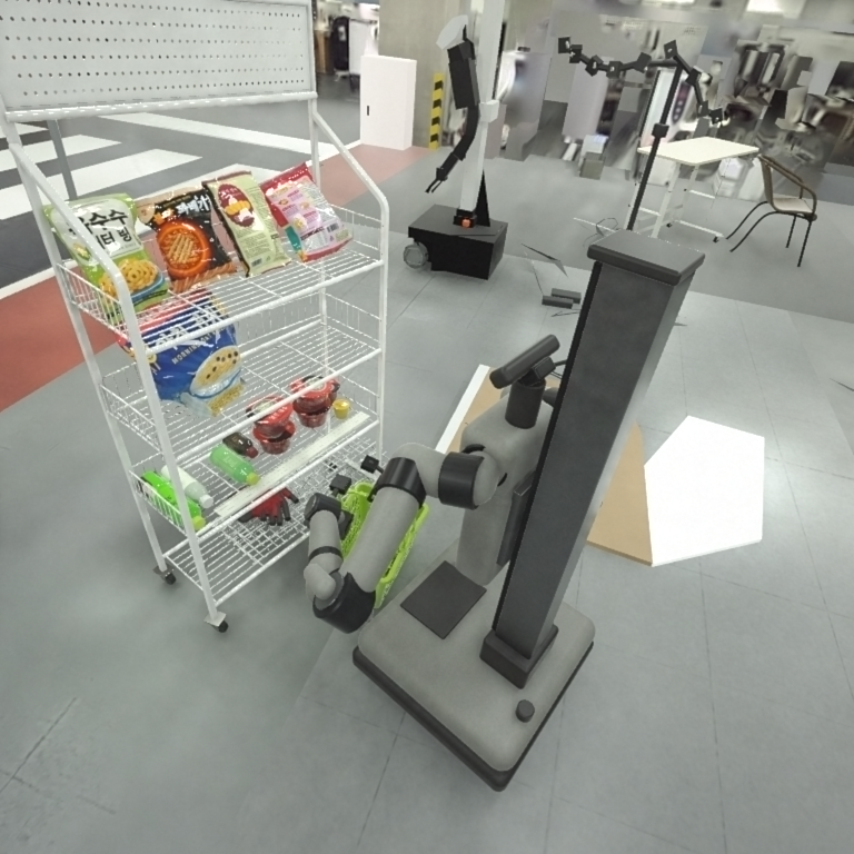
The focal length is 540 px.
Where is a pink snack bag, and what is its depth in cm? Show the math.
Position in the image: (325, 228)
Endpoints: (282, 228), (326, 200)
Size in pixels = √((326 − 282)² + (228 − 200)²) = 52 px
Physical size ≈ 13.6 cm
Depth = focal length × physical size / size in pixels = 540 × 13.6 / 52 = 141.2 cm
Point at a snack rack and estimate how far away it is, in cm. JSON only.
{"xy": [179, 97], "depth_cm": 110.8}
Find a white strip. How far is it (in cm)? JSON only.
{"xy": [269, 482], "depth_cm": 151.0}
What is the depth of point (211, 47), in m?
1.118
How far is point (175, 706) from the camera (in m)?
1.393
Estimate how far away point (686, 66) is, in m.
1.673
